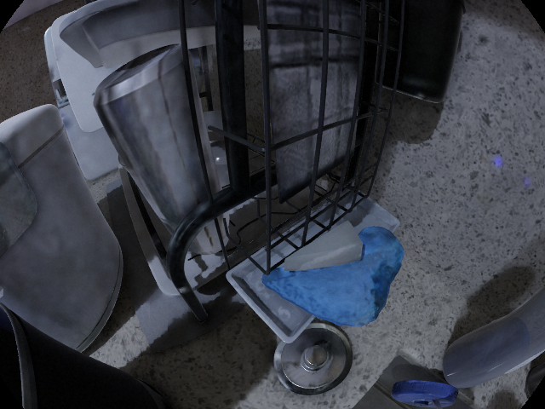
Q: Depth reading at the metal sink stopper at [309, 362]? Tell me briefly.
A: Approximately 16.1 centimetres.
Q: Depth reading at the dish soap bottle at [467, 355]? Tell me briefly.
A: Approximately 11.6 centimetres.
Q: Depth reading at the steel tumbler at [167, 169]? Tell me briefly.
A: Approximately 11.1 centimetres.
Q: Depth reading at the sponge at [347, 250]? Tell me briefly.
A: Approximately 13.5 centimetres.
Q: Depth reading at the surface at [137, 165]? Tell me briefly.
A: Approximately 10.4 centimetres.
